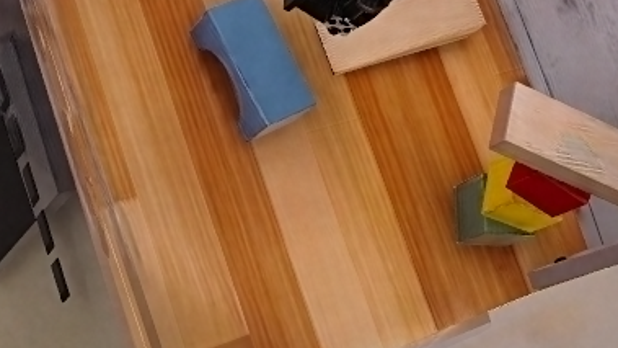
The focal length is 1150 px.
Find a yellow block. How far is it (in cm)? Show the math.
Pixel: (512, 208)
Opposite edges: (487, 175), (537, 230)
Span in pixels = sqrt((537 - 487)**2 + (230 - 175)**2) = 74 px
Physical span ~ 3.5 cm
Distance from the camera = focal length * physical span / span in pixels = 1150 * 3.5 / 74 = 54.4 cm
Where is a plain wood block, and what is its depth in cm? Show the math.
Pixel: (543, 147)
Opposite edges: (571, 185), (599, 120)
Span in pixels = sqrt((599 - 571)**2 + (185 - 120)**2) = 71 px
Physical span ~ 3.2 cm
Distance from the camera = focal length * physical span / span in pixels = 1150 * 3.2 / 71 = 51.8 cm
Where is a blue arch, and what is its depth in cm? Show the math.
Pixel: (253, 44)
Opposite edges: (220, 4), (283, 125)
Span in pixels = sqrt((283 - 220)**2 + (125 - 4)**2) = 136 px
Physical span ~ 6.3 cm
Distance from the camera = focal length * physical span / span in pixels = 1150 * 6.3 / 136 = 53.3 cm
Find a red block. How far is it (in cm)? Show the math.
Pixel: (553, 196)
Opposite edges: (509, 178), (576, 208)
Span in pixels = sqrt((576 - 509)**2 + (208 - 178)**2) = 73 px
Physical span ~ 3.4 cm
Distance from the camera = focal length * physical span / span in pixels = 1150 * 3.4 / 73 = 53.6 cm
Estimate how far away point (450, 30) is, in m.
0.60
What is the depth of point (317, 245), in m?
0.54
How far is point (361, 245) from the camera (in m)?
0.56
